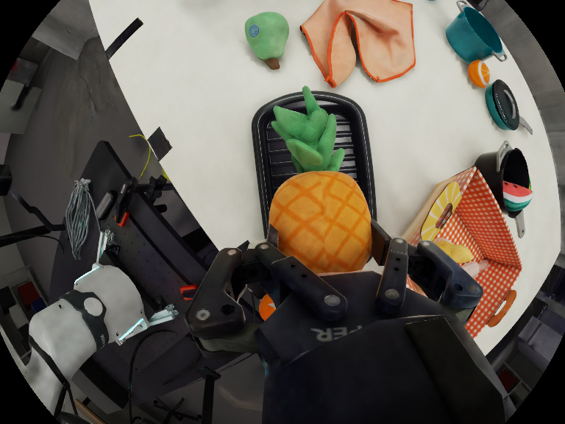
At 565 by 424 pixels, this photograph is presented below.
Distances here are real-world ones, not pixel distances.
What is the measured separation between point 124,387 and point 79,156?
167.0 centimetres

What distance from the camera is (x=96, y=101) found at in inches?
40.99

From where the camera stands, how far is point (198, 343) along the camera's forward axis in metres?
0.07

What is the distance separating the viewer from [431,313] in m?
0.07

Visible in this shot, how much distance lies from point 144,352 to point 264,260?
586 mm

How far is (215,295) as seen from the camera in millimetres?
81

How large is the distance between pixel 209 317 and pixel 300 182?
10.8 centimetres

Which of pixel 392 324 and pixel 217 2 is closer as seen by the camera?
pixel 392 324

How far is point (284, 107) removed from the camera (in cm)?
25.7

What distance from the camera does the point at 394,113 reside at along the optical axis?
10.73 inches

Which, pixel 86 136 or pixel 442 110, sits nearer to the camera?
pixel 442 110

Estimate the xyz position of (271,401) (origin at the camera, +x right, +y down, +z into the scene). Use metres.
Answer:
(-0.003, 0.051, 0.041)

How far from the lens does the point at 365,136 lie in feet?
0.82

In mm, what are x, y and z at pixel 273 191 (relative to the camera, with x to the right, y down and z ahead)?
(-13, -28, 294)

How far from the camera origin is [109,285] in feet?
0.93

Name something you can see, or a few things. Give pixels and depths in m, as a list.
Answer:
- orange slice toy [476,73]: 0.217 m
- orange cloth [388,59]: 0.246 m
- teal pot [458,50]: 0.226 m
- green plush toy [260,38]: 0.224 m
- grey adapter [101,211]: 0.337 m
- pineapple plush toy [339,215]: 0.139 m

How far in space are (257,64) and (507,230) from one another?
46.8cm

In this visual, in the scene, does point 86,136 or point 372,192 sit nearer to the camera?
point 372,192
